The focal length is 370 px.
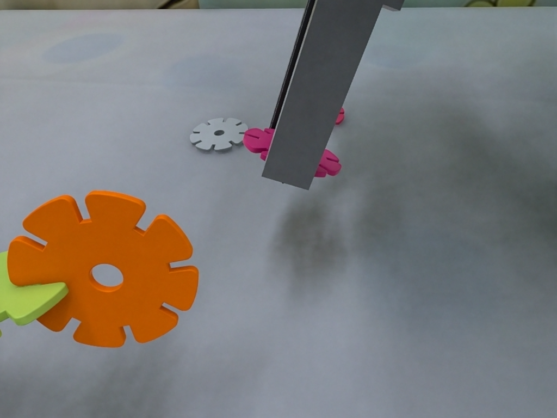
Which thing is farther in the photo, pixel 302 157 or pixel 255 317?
pixel 255 317

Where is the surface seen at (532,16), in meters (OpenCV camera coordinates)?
(0.211, -0.160, 0.306)

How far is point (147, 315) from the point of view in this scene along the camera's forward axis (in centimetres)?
7.1

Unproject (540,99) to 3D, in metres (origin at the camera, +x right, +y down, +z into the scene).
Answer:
(0.150, -0.063, 0.211)

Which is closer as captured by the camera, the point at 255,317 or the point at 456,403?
the point at 456,403

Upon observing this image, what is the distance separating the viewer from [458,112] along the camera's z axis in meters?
0.207

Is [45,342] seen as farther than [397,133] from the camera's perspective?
No

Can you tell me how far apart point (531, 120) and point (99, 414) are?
0.765 feet

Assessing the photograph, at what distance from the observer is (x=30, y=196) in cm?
18.0

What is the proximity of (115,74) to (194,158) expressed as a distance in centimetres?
14.1

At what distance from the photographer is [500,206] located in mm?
153

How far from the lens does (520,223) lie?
14.5 cm

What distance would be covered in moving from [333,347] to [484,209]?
0.293ft

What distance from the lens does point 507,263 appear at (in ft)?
0.434

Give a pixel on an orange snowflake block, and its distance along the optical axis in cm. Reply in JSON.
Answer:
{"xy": [59, 255], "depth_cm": 6.4}

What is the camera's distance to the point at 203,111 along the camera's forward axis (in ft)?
0.753

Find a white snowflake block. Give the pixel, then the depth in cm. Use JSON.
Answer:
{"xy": [202, 141], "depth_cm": 19.9}

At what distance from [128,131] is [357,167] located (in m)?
0.136

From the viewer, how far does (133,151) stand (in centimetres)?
20.2
